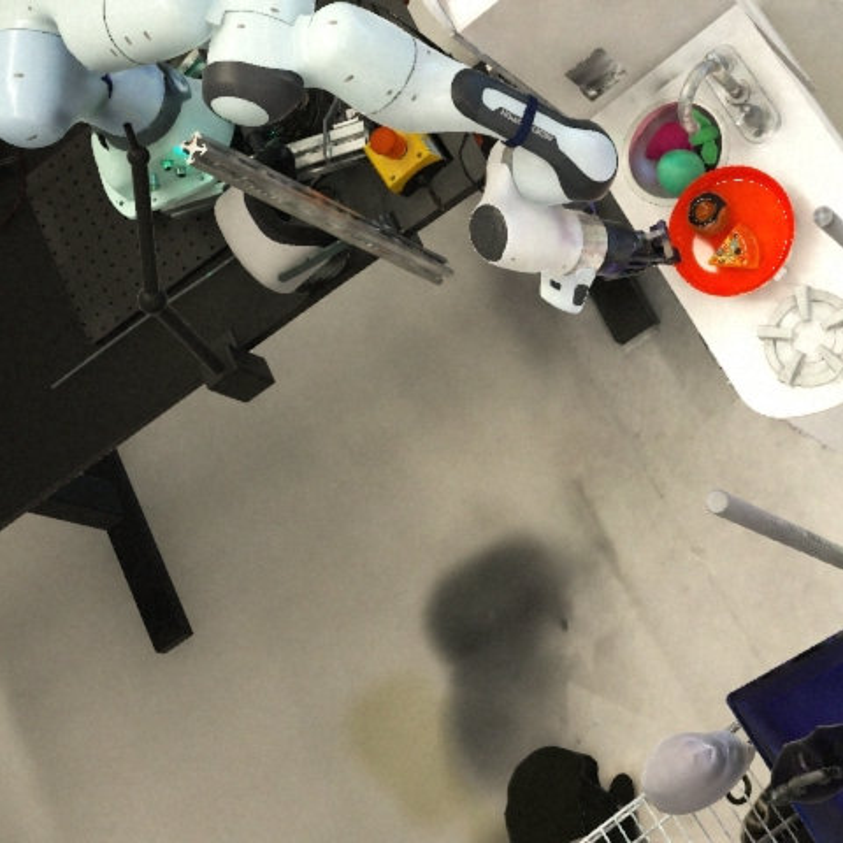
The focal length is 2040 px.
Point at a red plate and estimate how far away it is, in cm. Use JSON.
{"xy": [766, 215], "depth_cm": 276.5}
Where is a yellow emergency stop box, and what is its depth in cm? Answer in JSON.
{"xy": [404, 176], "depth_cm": 267.8}
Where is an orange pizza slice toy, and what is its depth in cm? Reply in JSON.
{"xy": [745, 250], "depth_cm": 274.9}
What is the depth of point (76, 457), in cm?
288.2
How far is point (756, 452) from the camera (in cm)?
322.3
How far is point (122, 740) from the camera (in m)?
3.62
